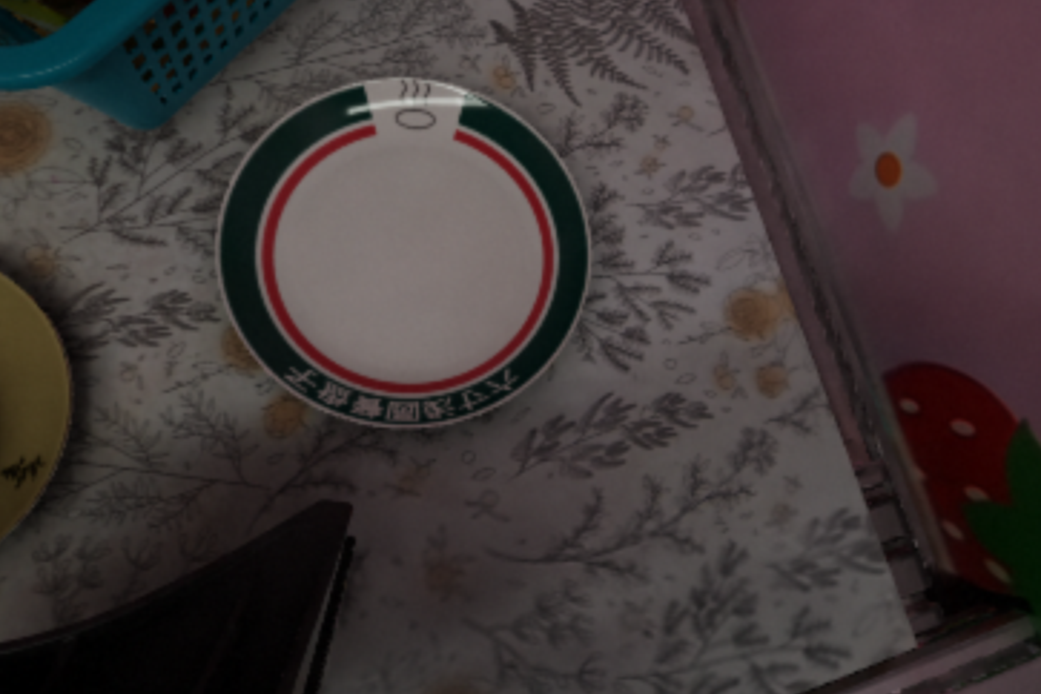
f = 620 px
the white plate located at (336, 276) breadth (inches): 7
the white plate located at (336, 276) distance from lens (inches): 12
